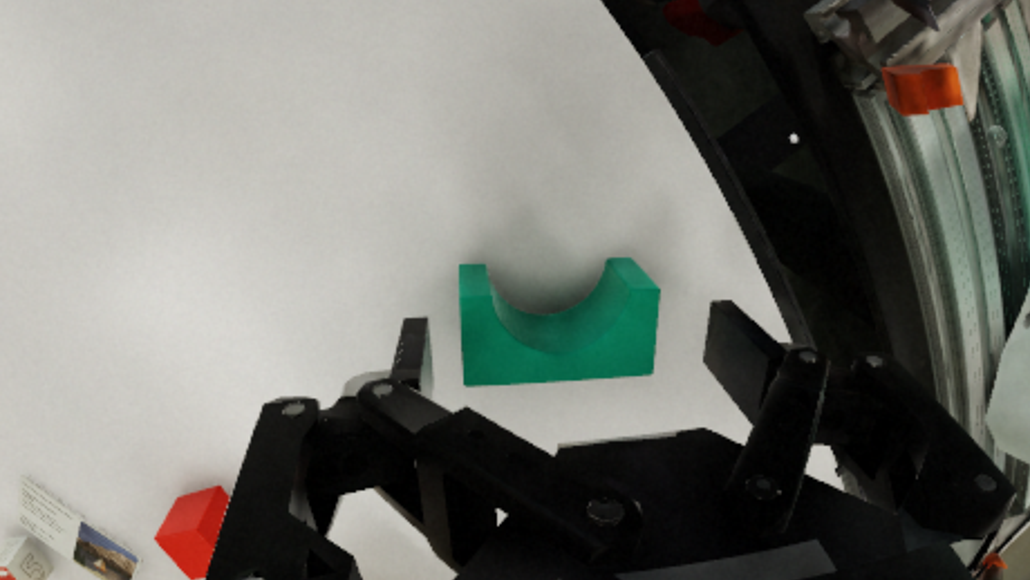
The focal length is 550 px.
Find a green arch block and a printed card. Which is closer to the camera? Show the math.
Green arch block: pixel (628, 314), depth ~ 15.6 cm
Printed card: pixel (68, 540), depth ~ 24.8 cm
Depths: 15.6 < 24.8
Answer: green arch block
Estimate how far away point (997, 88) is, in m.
0.15
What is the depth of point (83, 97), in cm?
16.1
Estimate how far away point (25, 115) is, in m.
0.16
